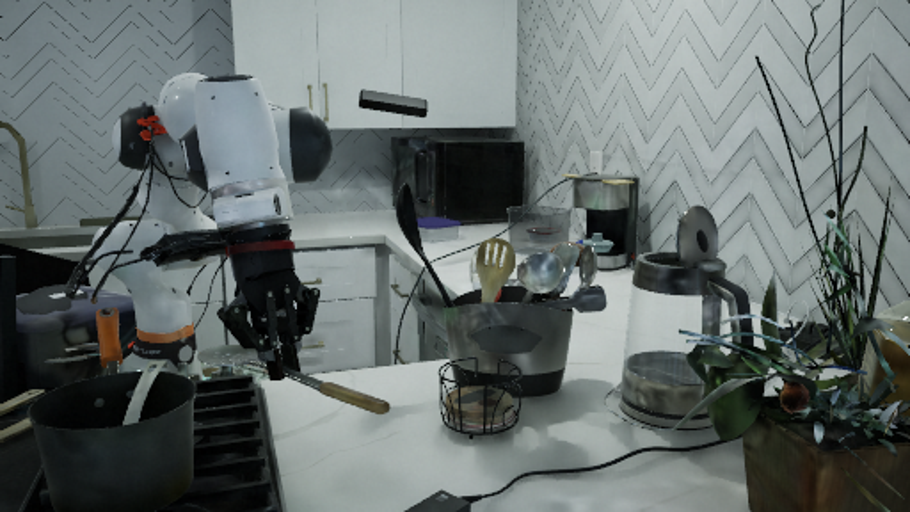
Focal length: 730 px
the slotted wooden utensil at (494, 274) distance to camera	43.4 inches
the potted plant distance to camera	28.1 inches
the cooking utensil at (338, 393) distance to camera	31.5 inches
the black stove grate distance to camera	32.8 inches
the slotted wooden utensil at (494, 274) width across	2.2 inches
